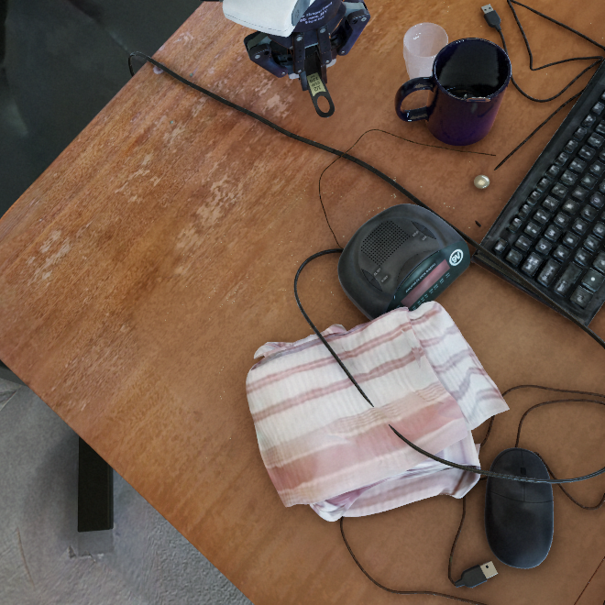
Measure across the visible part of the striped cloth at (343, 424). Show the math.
Actual size ≈ 23.9 cm
Endpoints: (258, 447), (495, 385)
Size in pixels = √((495 - 258)² + (447 - 385)²) = 245 px
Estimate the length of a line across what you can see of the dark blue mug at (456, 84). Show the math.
Actual size ≈ 11.9 cm
Endpoints: (431, 133), (482, 38)
Size in pixels = √((482 - 431)² + (133 - 38)²) = 108 px
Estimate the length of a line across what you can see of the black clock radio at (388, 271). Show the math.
Actual size ≈ 13.2 cm
Endpoints: (355, 305), (441, 219)
Size in pixels = √((441 - 355)² + (305 - 219)²) = 122 px
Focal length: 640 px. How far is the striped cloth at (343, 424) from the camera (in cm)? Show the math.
Distance from the camera = focal length × actual size / size in pixels = 640 × 23.9 / 245 = 62.4 cm
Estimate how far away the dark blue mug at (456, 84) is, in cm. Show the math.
Distance from the camera = focal length × actual size / size in pixels = 640 × 11.9 / 108 = 70.5 cm
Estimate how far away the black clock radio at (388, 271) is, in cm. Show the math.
Distance from the camera = focal length × actual size / size in pixels = 640 × 13.2 / 122 = 69.2 cm
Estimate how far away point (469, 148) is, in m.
0.767
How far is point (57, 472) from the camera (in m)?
1.508
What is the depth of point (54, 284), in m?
0.792
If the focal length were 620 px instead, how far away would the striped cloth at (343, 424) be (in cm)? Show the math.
Distance from the camera = focal length × actual size / size in pixels = 620 × 23.9 / 245 = 60.5 cm
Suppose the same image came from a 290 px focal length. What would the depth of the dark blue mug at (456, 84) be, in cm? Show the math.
Distance from the camera = focal length × actual size / size in pixels = 290 × 11.9 / 108 = 32.0 cm
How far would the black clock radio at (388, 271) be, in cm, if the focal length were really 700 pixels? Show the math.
Distance from the camera = focal length × actual size / size in pixels = 700 × 13.2 / 122 = 75.7 cm
